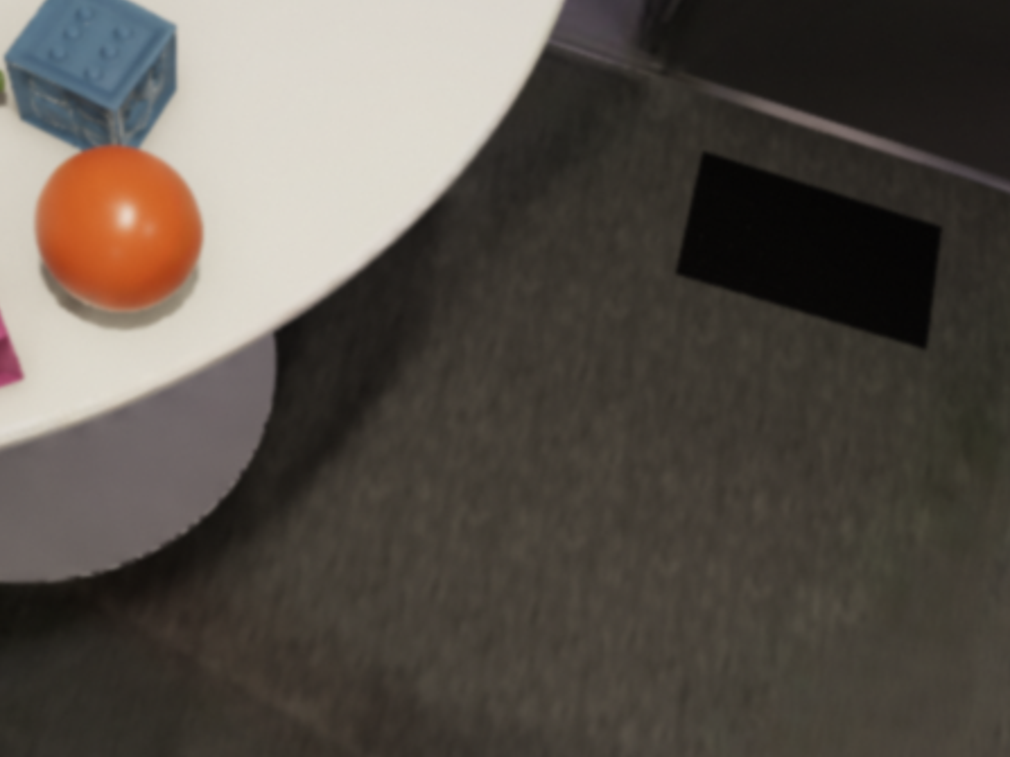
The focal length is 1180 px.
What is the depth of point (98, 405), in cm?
53.6
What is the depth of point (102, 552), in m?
1.53
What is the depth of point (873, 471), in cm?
184.0
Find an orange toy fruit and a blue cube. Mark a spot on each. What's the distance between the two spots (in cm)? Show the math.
Orange toy fruit: at (109, 204), depth ≈ 49.3 cm
Blue cube: at (57, 75), depth ≈ 52.6 cm
Gap across the image ≈ 7.2 cm
Depth gap = 52.6 - 49.3 = 3.3 cm
Total distance = √(gap across the image² + depth gap²) = √(7.2² + 3.3²) = 7.9 cm
